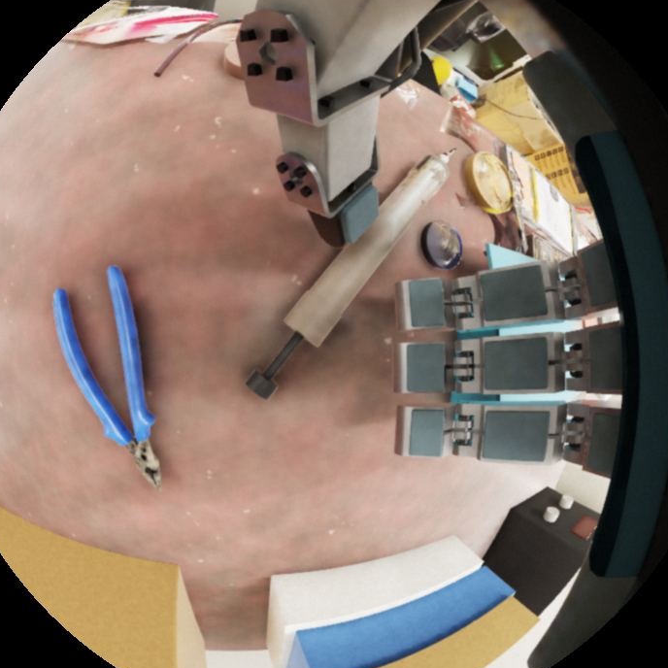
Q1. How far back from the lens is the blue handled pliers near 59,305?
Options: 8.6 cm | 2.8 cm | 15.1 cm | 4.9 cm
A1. 8.6 cm

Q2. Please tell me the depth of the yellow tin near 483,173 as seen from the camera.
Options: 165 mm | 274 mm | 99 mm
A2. 165 mm

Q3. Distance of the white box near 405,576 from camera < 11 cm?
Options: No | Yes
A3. No

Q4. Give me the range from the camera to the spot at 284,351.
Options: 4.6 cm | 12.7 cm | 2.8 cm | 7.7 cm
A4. 12.7 cm

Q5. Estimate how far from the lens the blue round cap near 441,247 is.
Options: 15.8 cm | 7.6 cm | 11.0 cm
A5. 15.8 cm

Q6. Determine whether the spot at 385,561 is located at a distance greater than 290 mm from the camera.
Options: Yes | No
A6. No

